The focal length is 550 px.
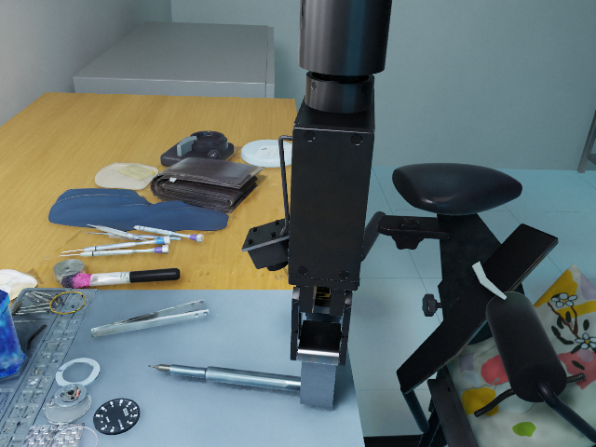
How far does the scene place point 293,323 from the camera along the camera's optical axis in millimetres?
329

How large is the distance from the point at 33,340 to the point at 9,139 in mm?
526

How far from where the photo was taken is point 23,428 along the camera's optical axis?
0.380 metres

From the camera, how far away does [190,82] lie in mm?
1233

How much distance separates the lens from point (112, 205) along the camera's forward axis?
0.655 m

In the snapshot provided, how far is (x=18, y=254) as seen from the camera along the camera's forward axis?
57.6cm

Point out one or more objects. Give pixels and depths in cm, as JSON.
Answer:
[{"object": "white spacer ring", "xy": [60, 377], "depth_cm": 42.0}, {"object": "dark blue cloth", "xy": [175, 214], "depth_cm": 65.6}, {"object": "black watch dial", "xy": [115, 423], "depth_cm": 38.5}, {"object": "small bag", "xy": [117, 179], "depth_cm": 72.8}, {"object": "grey precision screwdriver", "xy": [263, 380], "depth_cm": 40.5}, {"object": "brown leather wallet", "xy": [226, 176], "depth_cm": 69.3}]

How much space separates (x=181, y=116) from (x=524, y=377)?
70.7 centimetres

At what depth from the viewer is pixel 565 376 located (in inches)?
26.30

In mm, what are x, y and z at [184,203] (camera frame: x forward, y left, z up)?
(681, 141, 25)

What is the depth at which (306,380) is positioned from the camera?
15.15 inches

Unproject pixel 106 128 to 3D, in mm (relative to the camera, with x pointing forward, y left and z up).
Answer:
(929, 325, 160)

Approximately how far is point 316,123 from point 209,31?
5.426 feet

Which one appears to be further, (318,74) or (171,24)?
(171,24)

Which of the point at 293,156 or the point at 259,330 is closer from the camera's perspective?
the point at 293,156

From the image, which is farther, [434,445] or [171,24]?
[171,24]

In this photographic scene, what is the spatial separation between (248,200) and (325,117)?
0.438 meters

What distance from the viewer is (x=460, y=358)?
0.948 m
